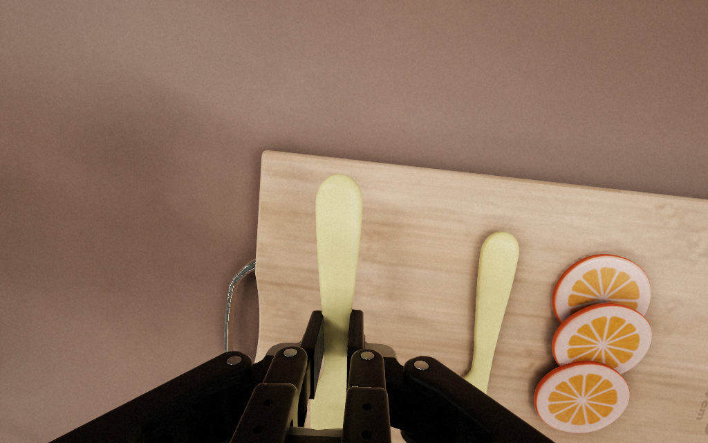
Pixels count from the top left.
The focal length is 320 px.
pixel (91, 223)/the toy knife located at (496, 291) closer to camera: The toy knife located at (496, 291).
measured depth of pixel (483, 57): 0.195 meters.
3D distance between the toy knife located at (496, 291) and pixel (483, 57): 0.142 meters.
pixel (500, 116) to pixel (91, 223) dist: 0.285 meters.
